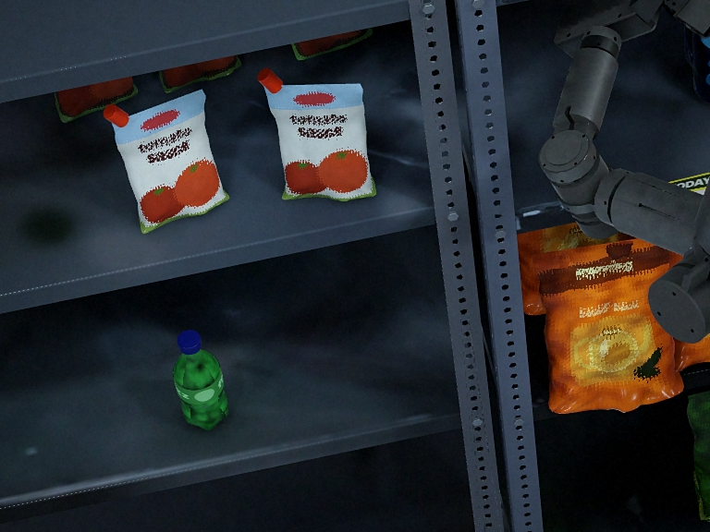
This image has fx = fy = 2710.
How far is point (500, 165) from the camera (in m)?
3.02
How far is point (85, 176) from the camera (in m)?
3.16
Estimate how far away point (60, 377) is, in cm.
349.5
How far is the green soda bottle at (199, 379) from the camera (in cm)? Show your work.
Physical size: about 5.9 cm
Opposite edges: (175, 385), (221, 374)
Size in pixels = sqrt((221 - 175)^2 + (385 - 374)^2) = 47 px
Distance = focal length * physical size / size in pixels = 2710 * 5.9 / 47 = 340.2 cm
